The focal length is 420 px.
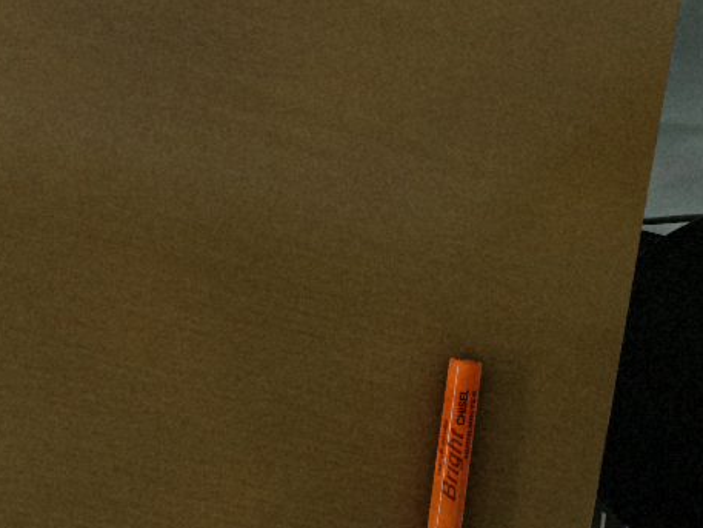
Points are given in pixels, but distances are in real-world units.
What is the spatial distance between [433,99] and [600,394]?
0.207 m

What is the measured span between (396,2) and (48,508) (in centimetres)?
36.2

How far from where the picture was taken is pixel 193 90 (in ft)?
0.872

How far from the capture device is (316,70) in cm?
26.6

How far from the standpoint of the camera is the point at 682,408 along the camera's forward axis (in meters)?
0.522

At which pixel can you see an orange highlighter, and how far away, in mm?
(471, 371), 226 mm

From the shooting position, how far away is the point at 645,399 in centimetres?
51.3

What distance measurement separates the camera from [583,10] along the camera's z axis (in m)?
0.269

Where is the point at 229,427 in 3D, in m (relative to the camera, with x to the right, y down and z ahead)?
(-0.068, 0.093, 0.242)

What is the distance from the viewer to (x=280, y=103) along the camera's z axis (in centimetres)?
26.4

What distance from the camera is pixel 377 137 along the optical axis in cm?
26.1

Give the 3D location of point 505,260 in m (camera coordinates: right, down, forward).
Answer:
(0.094, -0.002, 0.251)

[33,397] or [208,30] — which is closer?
[33,397]

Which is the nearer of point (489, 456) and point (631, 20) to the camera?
point (489, 456)

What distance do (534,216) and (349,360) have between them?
14.3cm

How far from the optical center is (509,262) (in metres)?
0.250

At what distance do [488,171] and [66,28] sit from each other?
0.276m
